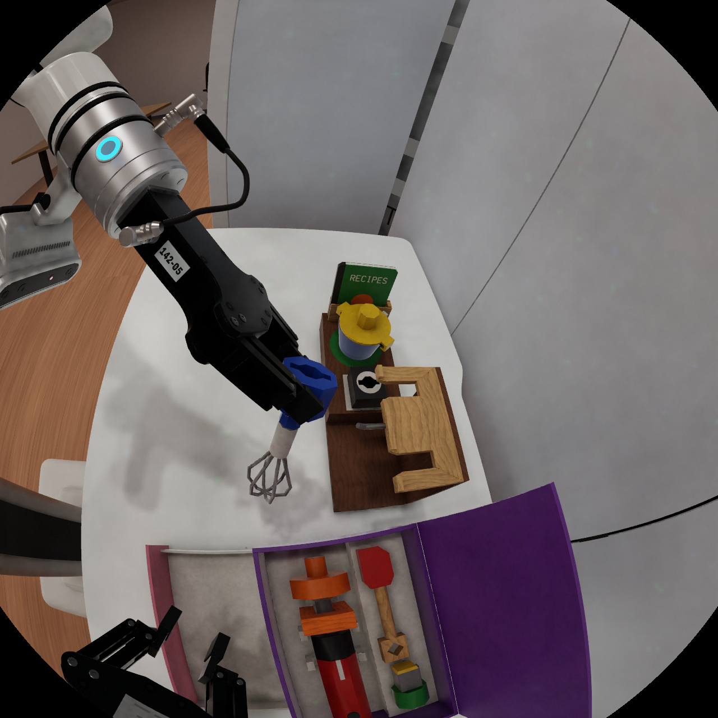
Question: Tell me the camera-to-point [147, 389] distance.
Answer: 358 millimeters

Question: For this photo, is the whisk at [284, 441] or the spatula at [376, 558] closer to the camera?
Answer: The whisk

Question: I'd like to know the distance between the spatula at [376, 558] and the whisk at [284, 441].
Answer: 146 millimeters

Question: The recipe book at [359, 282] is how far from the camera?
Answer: 390 millimeters

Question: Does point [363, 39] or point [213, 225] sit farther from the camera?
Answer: Point [213, 225]

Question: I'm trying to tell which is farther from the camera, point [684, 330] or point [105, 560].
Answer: Point [105, 560]

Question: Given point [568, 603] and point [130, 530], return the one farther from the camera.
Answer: Point [130, 530]

